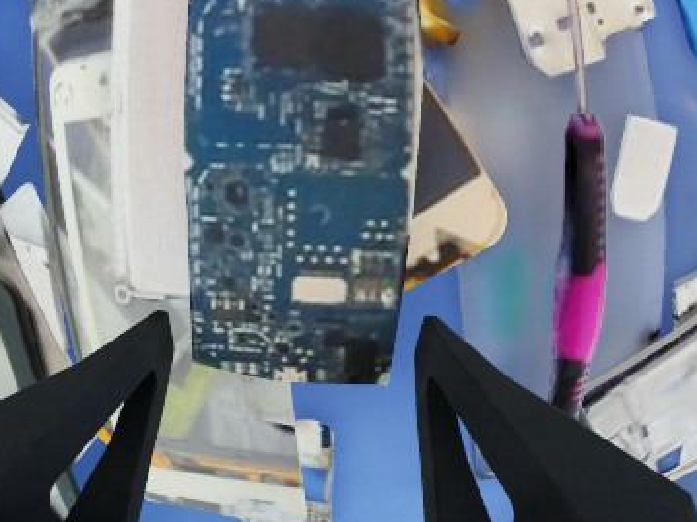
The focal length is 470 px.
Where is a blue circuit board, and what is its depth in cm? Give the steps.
Position in the image: (270, 276)
Endpoints: (184, 120), (418, 126)
Size in the image = √((418 - 184)² + (126 - 120)²) = 234 px
Actual size ≈ 5.0 cm
Depth = focal length · actual size / size in the image = 470 · 5.0 / 234 = 10.0 cm
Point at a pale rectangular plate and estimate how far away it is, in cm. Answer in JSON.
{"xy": [167, 278], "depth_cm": 10.9}
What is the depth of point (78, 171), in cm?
11.5
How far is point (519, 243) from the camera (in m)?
0.126
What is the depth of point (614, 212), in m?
0.115
